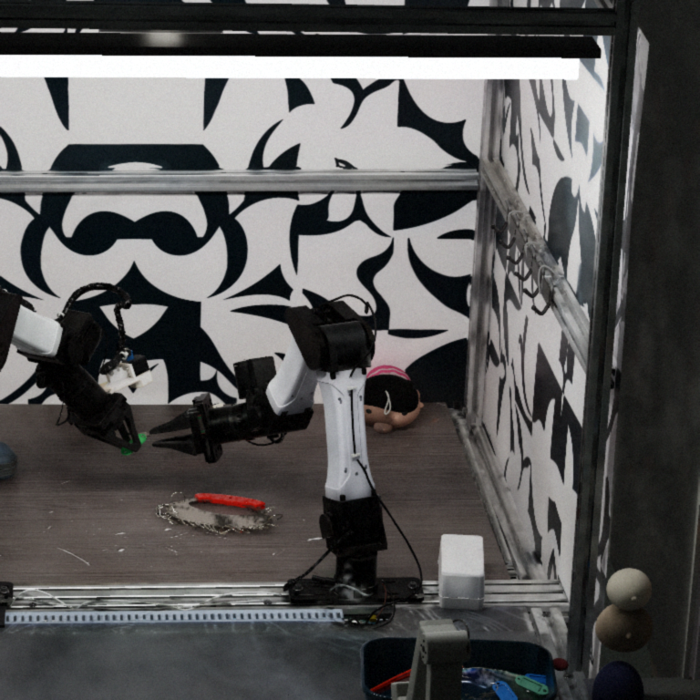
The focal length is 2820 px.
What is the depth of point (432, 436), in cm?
482.1
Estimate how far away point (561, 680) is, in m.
4.015
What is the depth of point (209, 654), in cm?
404.1
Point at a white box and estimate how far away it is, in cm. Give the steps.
Position in the image: (453, 555)
Endpoints: (438, 572), (483, 572)
Size in pixels = 483 - 438 = 45 px
True size ~ 7.0 cm
Distance = focal length * true size / size in pixels = 2820 * 7.0 / 45 = 438.7 cm
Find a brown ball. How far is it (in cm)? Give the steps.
Position in the image: (626, 635)
Endpoints: (623, 568), (623, 652)
Size in pixels = 652 - 568 = 84 px
True size ~ 12.0 cm
Distance = focal length * true size / size in pixels = 2820 * 12.0 / 84 = 402.9 cm
